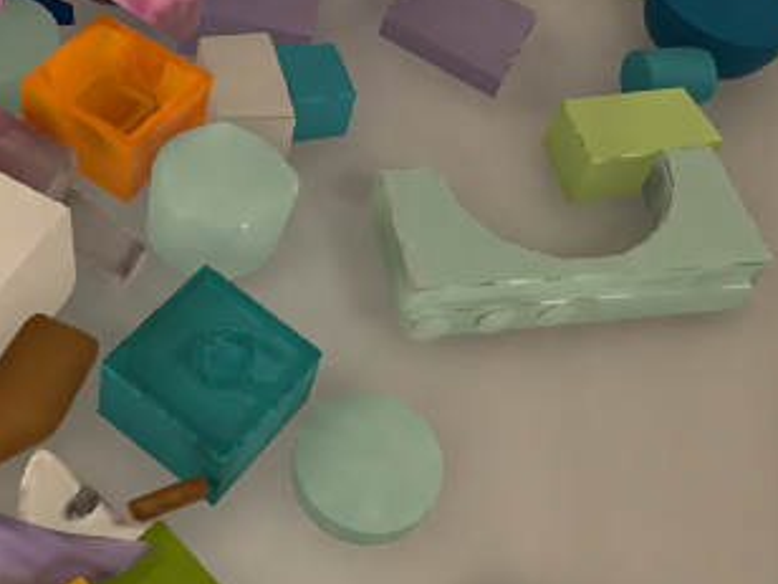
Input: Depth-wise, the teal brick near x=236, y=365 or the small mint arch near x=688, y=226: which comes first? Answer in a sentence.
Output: From the camera's viewpoint, the closer of the teal brick near x=236, y=365 and the small mint arch near x=688, y=226 is the teal brick.
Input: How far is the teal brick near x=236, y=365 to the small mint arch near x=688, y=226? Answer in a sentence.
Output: The teal brick near x=236, y=365 and the small mint arch near x=688, y=226 sit about 6.1 centimetres from each other.
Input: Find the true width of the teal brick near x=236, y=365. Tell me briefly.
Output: The teal brick near x=236, y=365 has a width of 1.8 centimetres.
